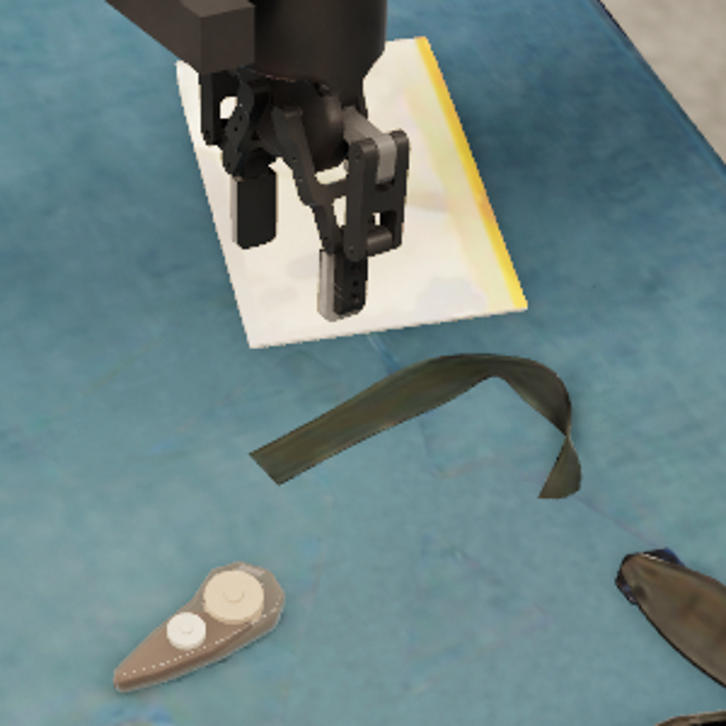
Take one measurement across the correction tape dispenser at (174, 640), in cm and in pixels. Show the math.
Real size ≈ 9.0 cm
Edge pixels: (114, 677), (275, 580)
Apparent size = √((275 - 114)² + (677 - 580)²) = 188 px
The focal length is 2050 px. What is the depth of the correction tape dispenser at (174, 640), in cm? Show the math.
Distance = focal length × real size / apparent size = 2050 × 9.0 / 188 = 98.1 cm
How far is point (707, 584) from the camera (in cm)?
103.1
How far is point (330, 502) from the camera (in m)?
1.028
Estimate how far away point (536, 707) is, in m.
0.982
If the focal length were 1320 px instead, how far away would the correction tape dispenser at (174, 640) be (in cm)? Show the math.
Distance = focal length × real size / apparent size = 1320 × 9.0 / 188 = 63.2 cm
